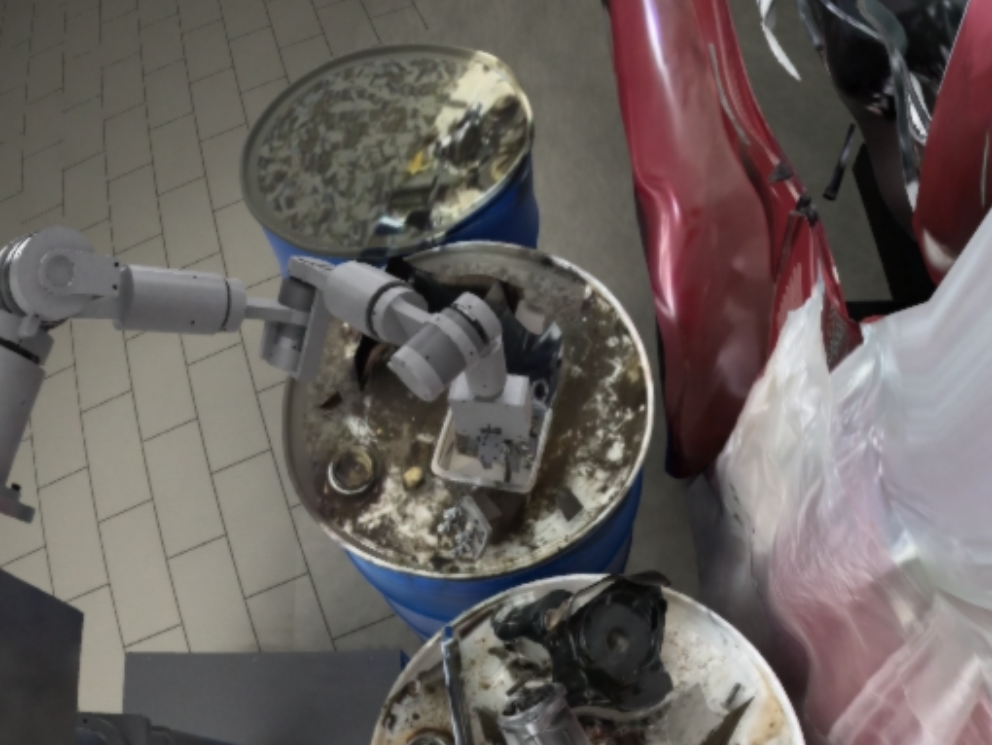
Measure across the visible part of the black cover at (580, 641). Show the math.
True span ~ 15.9 cm
Edge pixels: (580, 589), (582, 711)
Apparent span = sqrt((582 - 580)**2 + (711 - 589)**2) = 122 px
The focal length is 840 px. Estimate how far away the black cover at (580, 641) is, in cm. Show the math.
Distance = focal length * true span / apparent span = 840 * 15.9 / 122 = 109.5 cm
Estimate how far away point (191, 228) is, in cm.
248.3
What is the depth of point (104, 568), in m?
2.01
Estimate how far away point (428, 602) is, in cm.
133.0
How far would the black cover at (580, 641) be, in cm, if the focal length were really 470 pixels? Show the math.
Distance = focal length * true span / apparent span = 470 * 15.9 / 122 = 61.3 cm
